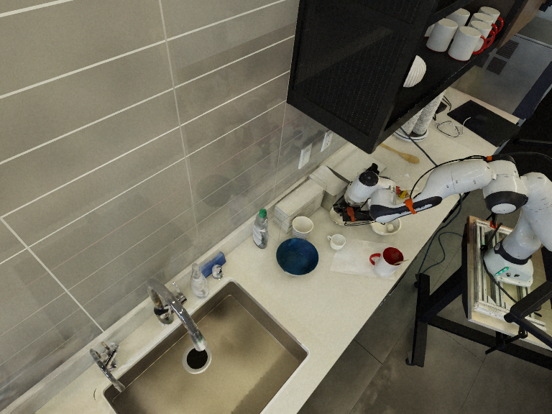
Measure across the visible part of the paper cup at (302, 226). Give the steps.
Actual size: about 9.6 cm
Opposite edges: (302, 216), (302, 238)
Size in the image = 238 - 216 = 22 px
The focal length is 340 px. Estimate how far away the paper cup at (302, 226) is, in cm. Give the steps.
Depth = focal length * actual size / size in the image = 340 * 9.6 / 22 = 148.4 cm
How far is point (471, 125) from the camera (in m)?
2.162
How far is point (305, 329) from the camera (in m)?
1.258
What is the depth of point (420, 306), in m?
2.105
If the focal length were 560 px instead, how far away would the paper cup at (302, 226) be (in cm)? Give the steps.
Depth = focal length * actual size / size in the image = 560 * 9.6 / 22 = 244.4 cm
